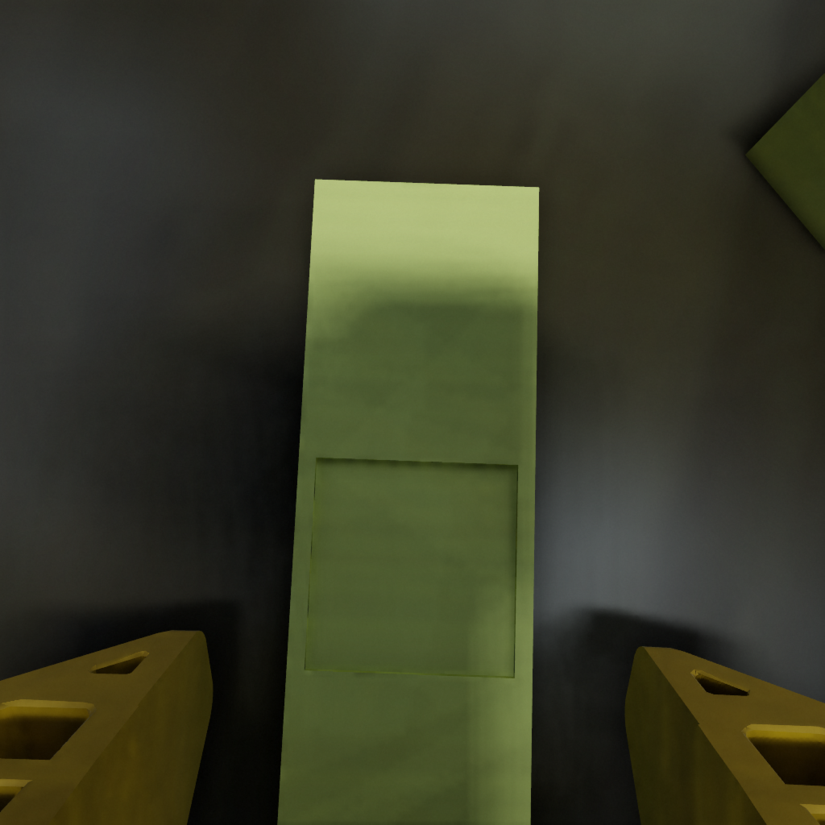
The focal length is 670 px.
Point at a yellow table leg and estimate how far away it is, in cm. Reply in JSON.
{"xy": [400, 281], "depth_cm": 8.7}
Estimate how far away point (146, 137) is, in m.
0.122
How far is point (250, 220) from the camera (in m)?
0.120
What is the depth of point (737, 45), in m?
0.124
